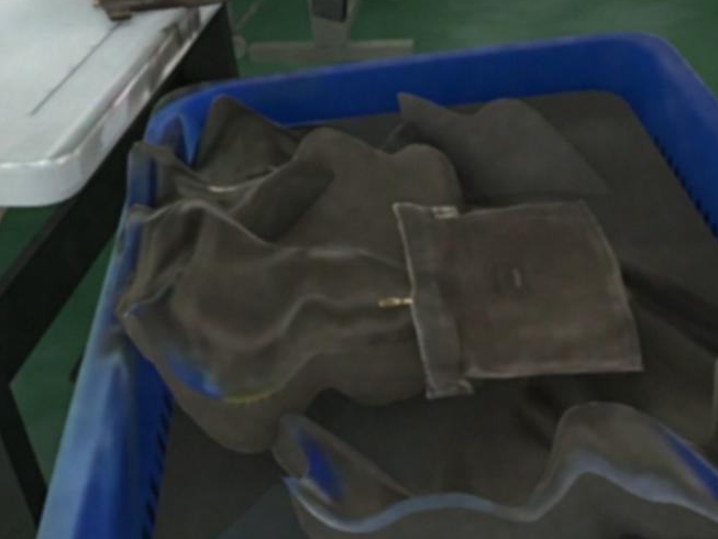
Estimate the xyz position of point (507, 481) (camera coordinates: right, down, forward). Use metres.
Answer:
(0.085, 0.121, 0.598)

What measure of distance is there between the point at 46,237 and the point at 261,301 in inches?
34.92

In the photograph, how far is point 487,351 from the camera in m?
0.625

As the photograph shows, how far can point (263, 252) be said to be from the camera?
741 millimetres

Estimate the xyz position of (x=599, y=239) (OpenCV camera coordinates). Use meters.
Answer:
(0.167, -0.021, 0.716)

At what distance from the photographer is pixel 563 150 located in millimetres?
873

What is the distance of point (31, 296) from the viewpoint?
4.805ft

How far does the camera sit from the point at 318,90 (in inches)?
40.76

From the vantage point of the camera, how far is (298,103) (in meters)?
1.040

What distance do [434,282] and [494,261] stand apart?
0.050 m

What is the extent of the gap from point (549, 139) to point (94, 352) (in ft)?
1.359

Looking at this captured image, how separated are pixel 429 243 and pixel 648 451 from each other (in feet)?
0.768

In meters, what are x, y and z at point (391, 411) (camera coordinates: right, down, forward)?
(0.021, 0.089, 0.660)

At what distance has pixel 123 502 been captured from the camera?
0.624m

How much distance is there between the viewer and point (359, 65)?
104.0cm

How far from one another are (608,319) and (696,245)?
18.0cm

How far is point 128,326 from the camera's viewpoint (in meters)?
0.689

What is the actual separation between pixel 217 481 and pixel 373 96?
514 millimetres
